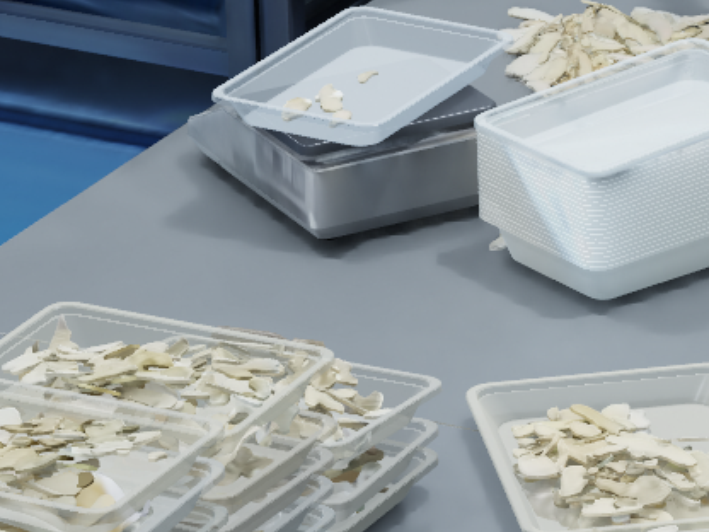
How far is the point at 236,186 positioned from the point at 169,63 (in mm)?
1943

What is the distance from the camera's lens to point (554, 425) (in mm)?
4121

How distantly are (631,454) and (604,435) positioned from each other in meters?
0.06

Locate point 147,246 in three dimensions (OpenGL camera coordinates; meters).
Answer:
(-0.169, 0.016, -4.509)

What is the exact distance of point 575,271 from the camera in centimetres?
438.2

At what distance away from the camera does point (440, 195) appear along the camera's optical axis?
451.9 centimetres

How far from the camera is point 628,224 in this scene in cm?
434.0

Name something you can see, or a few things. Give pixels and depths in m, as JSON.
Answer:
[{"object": "clear plastic tray", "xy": [348, 40], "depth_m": 4.660}]

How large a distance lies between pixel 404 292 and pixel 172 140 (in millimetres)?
391

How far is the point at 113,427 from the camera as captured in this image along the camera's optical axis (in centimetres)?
375.0

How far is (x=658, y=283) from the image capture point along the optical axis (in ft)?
14.46

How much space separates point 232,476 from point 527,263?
2.144 feet

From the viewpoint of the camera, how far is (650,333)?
14.165ft

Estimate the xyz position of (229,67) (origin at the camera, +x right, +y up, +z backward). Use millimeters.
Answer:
(-148, 234, -6510)

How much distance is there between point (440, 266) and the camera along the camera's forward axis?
4.45 m
